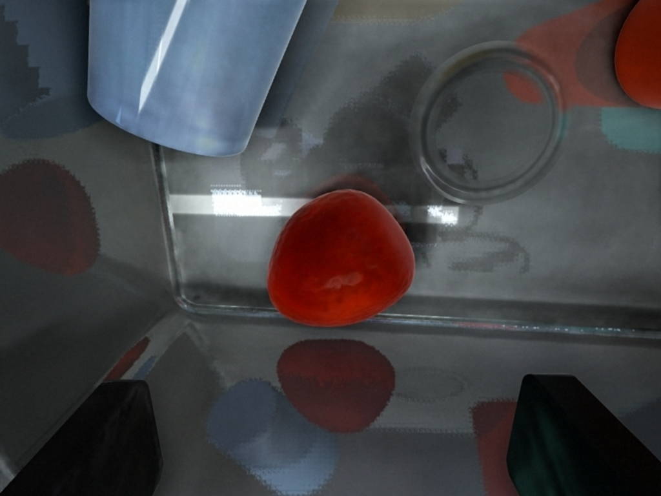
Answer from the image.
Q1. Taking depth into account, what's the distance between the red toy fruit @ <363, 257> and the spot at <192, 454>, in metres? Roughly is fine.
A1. Somewhere around 0.07 metres.

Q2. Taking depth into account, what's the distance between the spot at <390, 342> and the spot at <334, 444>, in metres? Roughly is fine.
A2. Somewhere around 0.04 metres.

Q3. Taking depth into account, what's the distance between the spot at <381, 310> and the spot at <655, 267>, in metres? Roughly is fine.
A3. Somewhere around 0.09 metres.

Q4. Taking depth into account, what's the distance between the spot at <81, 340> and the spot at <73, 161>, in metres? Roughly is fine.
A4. Somewhere around 0.05 metres.

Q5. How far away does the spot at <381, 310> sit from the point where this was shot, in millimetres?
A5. 111 millimetres, roughly.

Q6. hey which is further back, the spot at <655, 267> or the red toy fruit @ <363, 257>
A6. I think the spot at <655, 267>.

